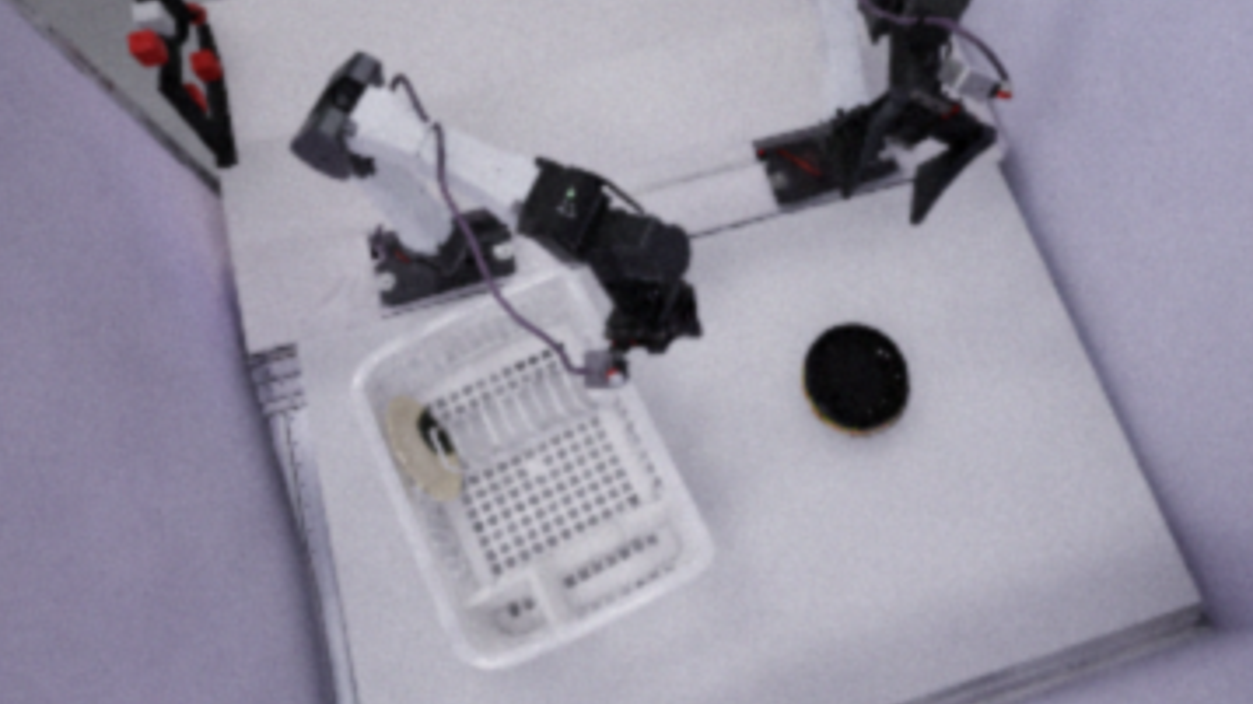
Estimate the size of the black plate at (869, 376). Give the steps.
Actual size ≈ 15.4 cm
Endpoints: (857, 322), (857, 430)
Size in the image = 430 - 322 = 108 px
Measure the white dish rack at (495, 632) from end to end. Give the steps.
Actual size ≈ 42.8 cm
Endpoints: (442, 315), (598, 626)
Size in the image = √((598 - 442)² + (626 - 315)²) = 348 px
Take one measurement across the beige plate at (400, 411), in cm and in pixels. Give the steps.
Actual size ≈ 14.7 cm
Endpoints: (392, 402), (455, 496)
Size in the image = √((455 - 392)² + (496 - 402)²) = 113 px
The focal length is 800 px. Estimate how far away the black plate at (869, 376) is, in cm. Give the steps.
Depth = focal length · actual size / size in the image = 800 · 15.4 / 108 = 114.1 cm
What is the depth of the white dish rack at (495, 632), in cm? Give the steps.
Depth = focal length · actual size / size in the image = 800 · 42.8 / 348 = 98.4 cm
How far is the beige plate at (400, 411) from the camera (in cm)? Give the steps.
Depth = focal length · actual size / size in the image = 800 · 14.7 / 113 = 104.1 cm
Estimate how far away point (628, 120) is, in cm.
127.4
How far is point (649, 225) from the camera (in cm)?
78.3
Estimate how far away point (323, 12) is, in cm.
130.8
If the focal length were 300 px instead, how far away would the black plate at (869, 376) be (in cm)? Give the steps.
Depth = focal length · actual size / size in the image = 300 · 15.4 / 108 = 42.8 cm
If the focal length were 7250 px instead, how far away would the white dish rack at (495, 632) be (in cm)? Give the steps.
Depth = focal length · actual size / size in the image = 7250 · 42.8 / 348 = 891.7 cm
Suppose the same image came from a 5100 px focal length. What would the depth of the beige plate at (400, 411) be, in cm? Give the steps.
Depth = focal length · actual size / size in the image = 5100 · 14.7 / 113 = 663.5 cm
